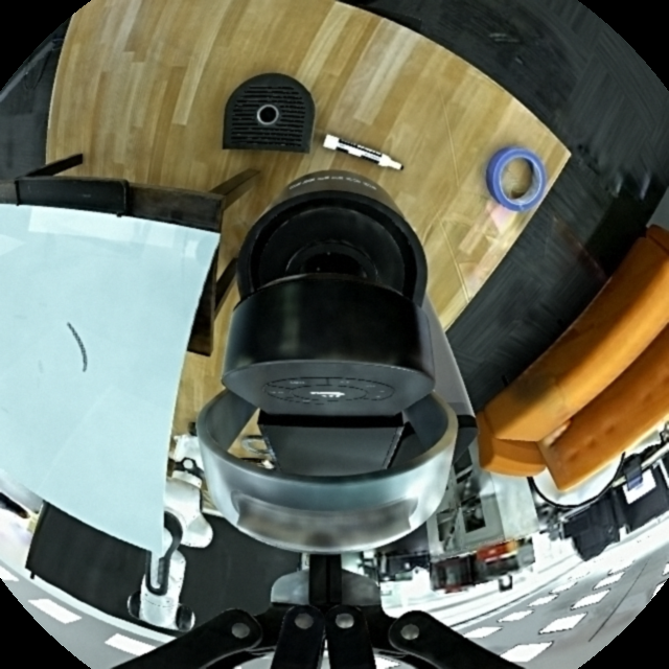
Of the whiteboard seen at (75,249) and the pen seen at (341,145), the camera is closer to the whiteboard.
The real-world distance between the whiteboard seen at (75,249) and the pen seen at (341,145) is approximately 33.5 centimetres.
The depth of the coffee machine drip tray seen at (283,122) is 28.9 centimetres.
